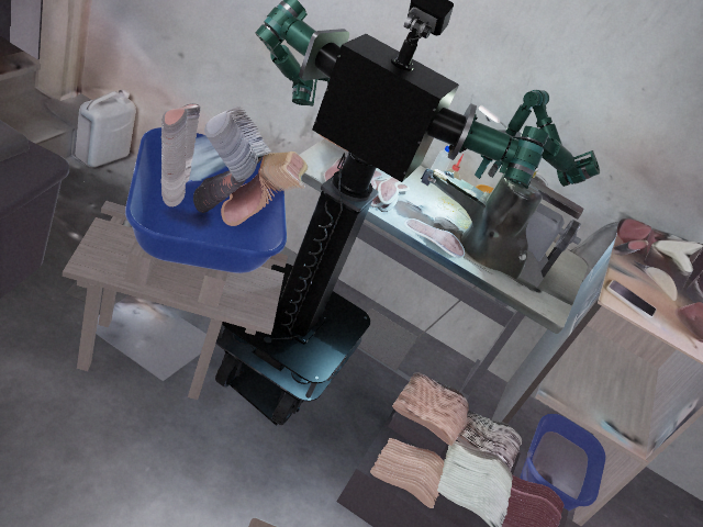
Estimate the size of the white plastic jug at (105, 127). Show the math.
Actual size ~ 37.2 cm
Edges: (102, 164), (109, 92)
Size in pixels = sqrt((109 - 102)**2 + (164 - 92)**2) = 72 px
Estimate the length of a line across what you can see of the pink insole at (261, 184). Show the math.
Actual size ~ 35.7 cm
Edges: (222, 206), (305, 160)
Size in pixels = sqrt((305 - 222)**2 + (206 - 160)**2) = 95 px
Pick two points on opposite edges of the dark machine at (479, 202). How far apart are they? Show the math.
Actual size ~ 53.6 cm
Edges: (425, 170), (550, 244)
Size in pixels = sqrt((550 - 425)**2 + (244 - 170)**2) = 145 px
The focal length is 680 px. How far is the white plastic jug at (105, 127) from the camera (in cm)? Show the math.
Depth = focal length * actual size / size in pixels = 680 * 37.2 / 72 = 351.3 cm
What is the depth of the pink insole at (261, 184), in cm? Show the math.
Depth = focal length * actual size / size in pixels = 680 * 35.7 / 95 = 255.5 cm
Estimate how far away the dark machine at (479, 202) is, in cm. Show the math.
Depth = focal length * actual size / size in pixels = 680 * 53.6 / 145 = 251.4 cm
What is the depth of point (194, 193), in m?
2.451
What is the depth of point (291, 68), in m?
2.242
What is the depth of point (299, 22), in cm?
203.0
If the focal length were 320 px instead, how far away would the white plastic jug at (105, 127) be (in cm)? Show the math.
Depth = focal length * actual size / size in pixels = 320 * 37.2 / 72 = 165.3 cm
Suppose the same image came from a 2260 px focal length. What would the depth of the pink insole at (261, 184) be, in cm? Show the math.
Depth = focal length * actual size / size in pixels = 2260 * 35.7 / 95 = 849.3 cm
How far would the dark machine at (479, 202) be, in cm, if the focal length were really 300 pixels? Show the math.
Depth = focal length * actual size / size in pixels = 300 * 53.6 / 145 = 110.9 cm
